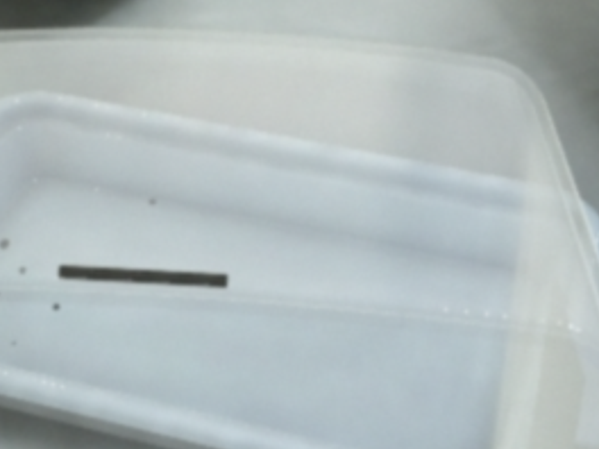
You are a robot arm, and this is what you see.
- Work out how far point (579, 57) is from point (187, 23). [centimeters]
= 11.7
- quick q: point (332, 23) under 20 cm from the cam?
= no
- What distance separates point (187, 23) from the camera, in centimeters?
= 43.7
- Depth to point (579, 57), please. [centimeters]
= 42.5
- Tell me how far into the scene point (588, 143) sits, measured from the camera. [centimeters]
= 39.0
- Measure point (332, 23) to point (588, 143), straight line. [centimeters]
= 9.2
